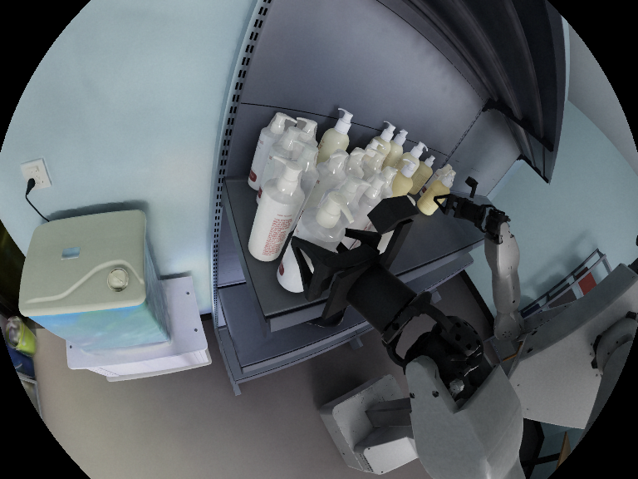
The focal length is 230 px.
> What's the depth of the white stand located at column 136, row 358 in this frame?
0.518 m
> What's the depth of the tank located at column 100, row 323 in this frame?
0.342 m
> What's the depth of the white pump bottle located at column 325, row 227 in this frame?
0.258 m
> What's the depth of point column 280, row 55 in this frame?
0.312 m
> What's the depth of point column 71, row 309 in this frame?
0.249 m
